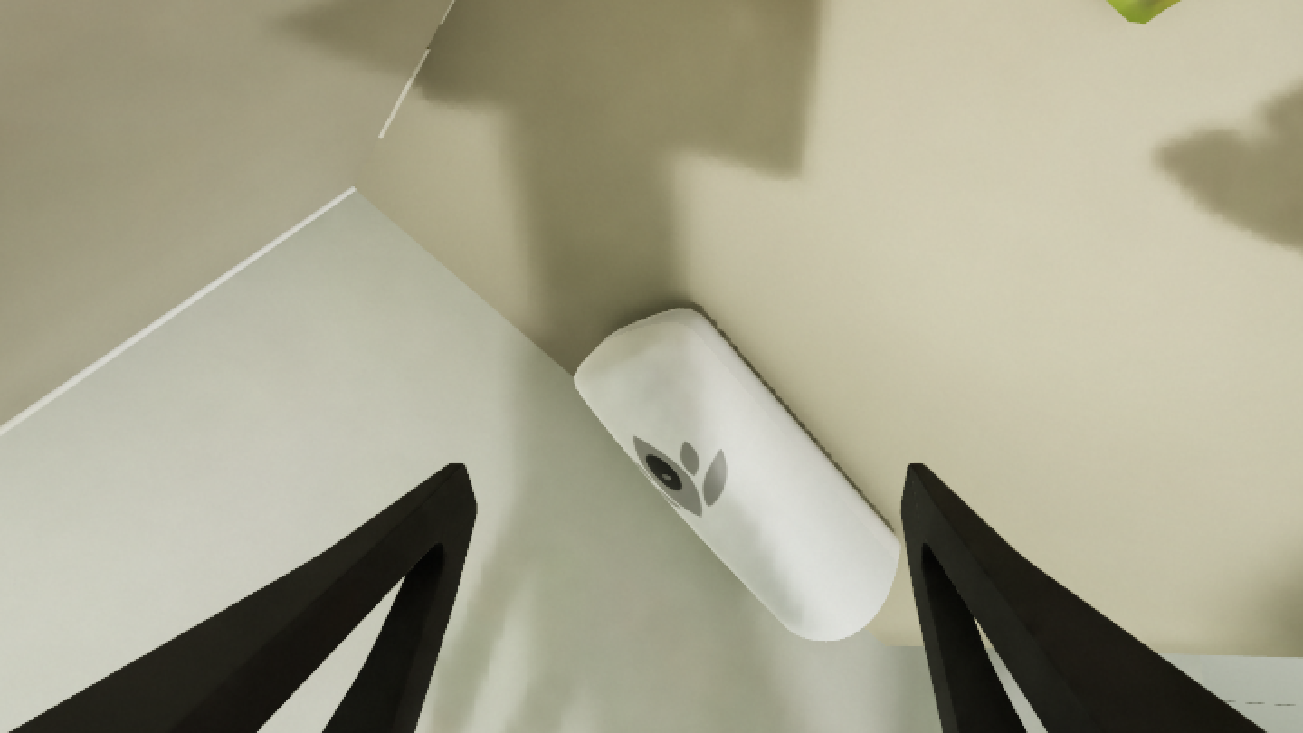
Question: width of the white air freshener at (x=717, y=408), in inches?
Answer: It measures about 2.9 in.

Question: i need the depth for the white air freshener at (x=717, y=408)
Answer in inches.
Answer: Roughly 11.3 in.

